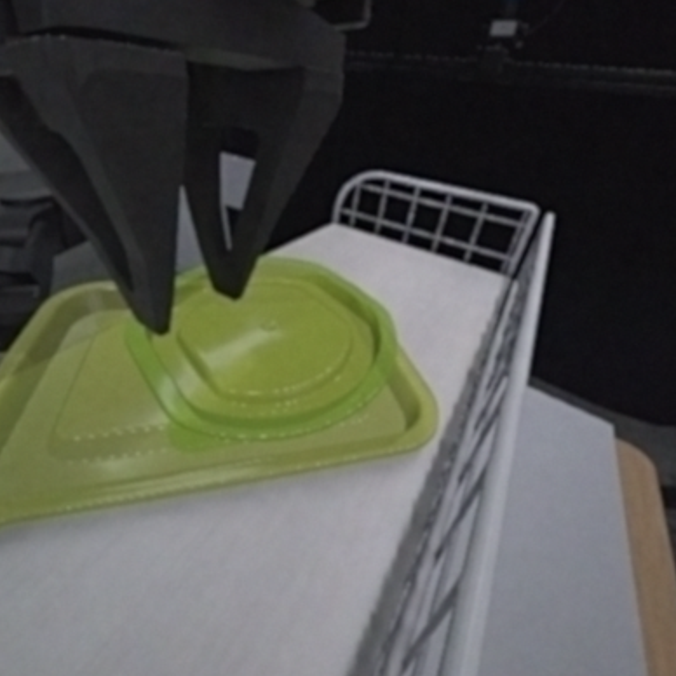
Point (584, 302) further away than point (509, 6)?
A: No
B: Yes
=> B
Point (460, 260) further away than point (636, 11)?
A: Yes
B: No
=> A
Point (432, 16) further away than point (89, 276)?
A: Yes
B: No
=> B
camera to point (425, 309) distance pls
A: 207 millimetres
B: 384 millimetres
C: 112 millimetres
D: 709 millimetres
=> A
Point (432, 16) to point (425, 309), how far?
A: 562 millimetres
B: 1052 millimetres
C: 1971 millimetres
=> B
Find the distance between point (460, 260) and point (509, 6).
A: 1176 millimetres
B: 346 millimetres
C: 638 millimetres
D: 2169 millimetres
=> C
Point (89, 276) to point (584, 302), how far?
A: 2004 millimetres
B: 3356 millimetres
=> A
